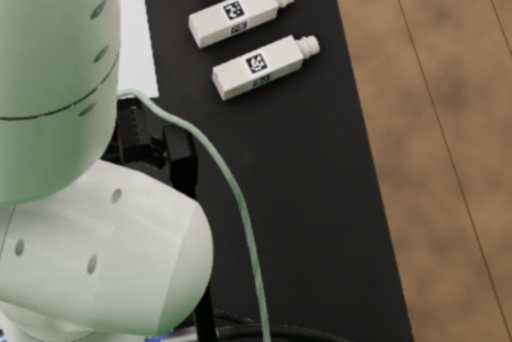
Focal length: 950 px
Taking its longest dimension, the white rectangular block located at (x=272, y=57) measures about 12.8 centimetres.
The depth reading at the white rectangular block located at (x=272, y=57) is 107.8 centimetres.
